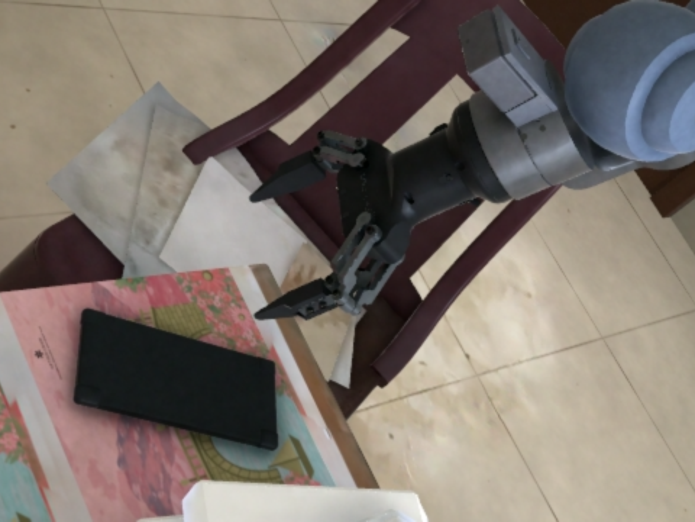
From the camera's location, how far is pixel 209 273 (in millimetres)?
908

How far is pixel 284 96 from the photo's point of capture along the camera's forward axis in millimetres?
1370

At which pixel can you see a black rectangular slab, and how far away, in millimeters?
(204,399), 818 millimeters

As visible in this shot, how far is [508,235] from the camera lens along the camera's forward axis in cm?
131.1

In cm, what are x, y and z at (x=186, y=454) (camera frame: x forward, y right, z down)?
(79.3, -11.9, 14.2)

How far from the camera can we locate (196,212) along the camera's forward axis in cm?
129.4

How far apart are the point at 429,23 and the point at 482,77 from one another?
0.712 m

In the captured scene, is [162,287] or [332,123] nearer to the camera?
[162,287]

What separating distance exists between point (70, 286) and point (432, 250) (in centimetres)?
64.5

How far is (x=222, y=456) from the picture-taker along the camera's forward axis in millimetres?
811

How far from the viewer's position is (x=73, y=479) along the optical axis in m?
0.730

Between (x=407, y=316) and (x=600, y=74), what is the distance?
0.795 meters

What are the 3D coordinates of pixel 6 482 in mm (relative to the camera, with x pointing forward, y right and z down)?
(702, -222, 144)

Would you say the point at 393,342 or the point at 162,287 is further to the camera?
the point at 393,342

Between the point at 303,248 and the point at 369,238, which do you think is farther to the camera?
the point at 303,248

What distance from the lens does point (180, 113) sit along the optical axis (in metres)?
1.385

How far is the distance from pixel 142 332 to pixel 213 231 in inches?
18.99

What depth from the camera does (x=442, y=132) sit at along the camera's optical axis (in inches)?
27.34
